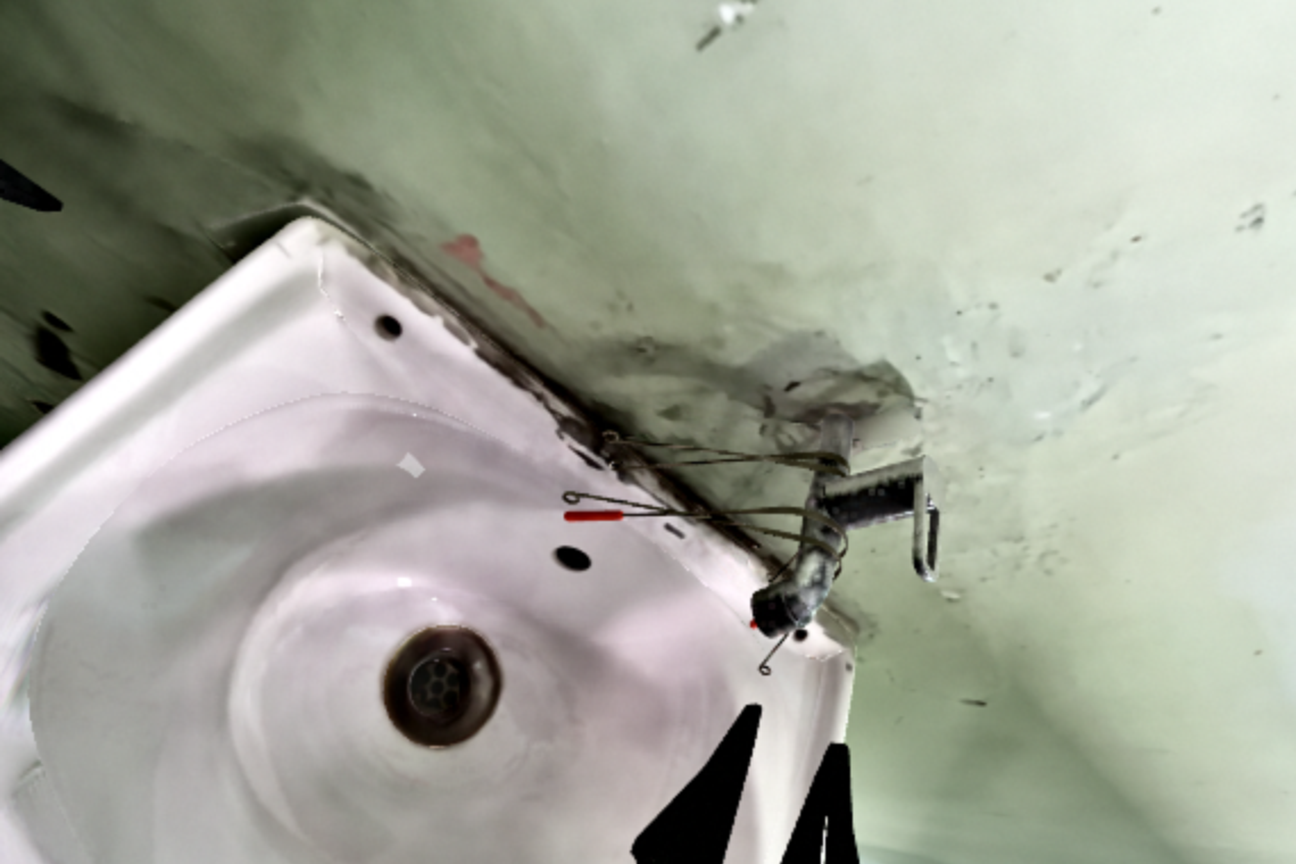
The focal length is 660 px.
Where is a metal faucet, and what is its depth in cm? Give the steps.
Position in the image: (806, 596)
Opposite edges: (760, 632), (832, 553)
Size in pixels = √((832 - 760)² + (632 - 553)²) = 107 px
Physical size ≈ 4.5 cm
Distance = focal length · physical size / size in pixels = 660 · 4.5 / 107 = 27.8 cm
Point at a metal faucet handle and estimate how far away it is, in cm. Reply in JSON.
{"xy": [906, 494], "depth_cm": 27.1}
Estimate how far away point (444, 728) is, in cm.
42.3
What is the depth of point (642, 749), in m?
0.45
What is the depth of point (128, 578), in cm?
24.8
